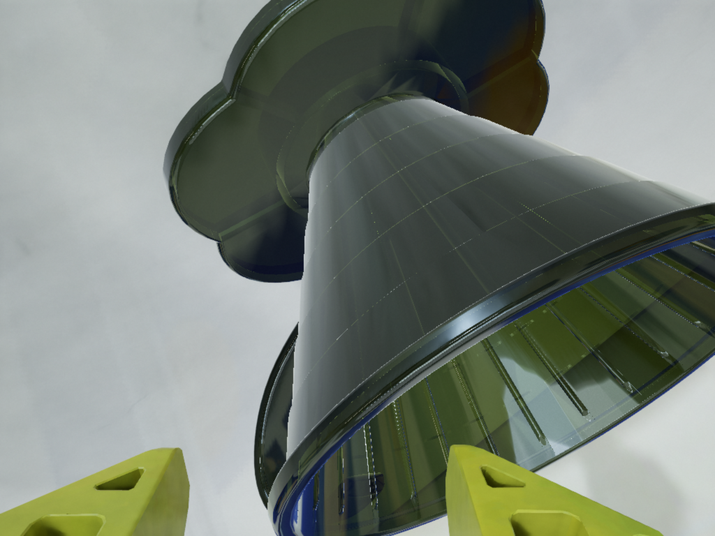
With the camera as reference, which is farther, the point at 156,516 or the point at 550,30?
the point at 550,30

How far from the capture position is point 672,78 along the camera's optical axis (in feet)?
0.755

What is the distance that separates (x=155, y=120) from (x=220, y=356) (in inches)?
4.36

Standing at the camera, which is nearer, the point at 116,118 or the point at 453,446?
the point at 453,446

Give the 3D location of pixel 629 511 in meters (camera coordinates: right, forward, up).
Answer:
(0.160, 0.426, -0.144)

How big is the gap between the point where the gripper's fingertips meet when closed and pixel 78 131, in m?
0.081

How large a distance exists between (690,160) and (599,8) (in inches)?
4.70

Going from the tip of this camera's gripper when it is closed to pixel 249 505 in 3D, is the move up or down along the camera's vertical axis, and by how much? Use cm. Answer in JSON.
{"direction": "down", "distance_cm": 9.3}

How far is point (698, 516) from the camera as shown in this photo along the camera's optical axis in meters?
0.398

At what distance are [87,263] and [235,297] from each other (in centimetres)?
5.2

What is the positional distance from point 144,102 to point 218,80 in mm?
16

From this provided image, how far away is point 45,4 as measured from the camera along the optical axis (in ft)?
0.409

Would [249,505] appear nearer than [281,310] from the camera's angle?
No

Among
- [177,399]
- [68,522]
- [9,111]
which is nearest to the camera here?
[68,522]

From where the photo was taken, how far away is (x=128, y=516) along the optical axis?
0.104 meters

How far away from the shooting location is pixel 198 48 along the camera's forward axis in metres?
0.145

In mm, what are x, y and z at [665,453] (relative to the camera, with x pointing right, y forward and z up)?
(176, 413, -106)

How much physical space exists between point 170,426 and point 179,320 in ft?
0.230

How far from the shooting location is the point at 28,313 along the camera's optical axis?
18.6 centimetres

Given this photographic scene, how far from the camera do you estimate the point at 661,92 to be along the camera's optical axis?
9.22 inches

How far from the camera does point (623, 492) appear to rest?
43.0cm

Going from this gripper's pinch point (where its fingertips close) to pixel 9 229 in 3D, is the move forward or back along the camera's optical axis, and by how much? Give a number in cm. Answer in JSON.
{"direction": "forward", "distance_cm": 3.0}

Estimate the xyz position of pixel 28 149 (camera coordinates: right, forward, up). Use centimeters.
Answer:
(-6.7, 14.6, 2.4)

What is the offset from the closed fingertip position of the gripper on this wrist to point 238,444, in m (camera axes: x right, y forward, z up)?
(-0.044, 0.181, -0.043)

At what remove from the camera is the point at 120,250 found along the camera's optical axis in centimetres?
18.2

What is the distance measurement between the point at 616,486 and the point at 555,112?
29.6cm

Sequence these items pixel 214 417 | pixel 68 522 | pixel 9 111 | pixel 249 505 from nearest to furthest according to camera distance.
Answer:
pixel 68 522, pixel 9 111, pixel 214 417, pixel 249 505
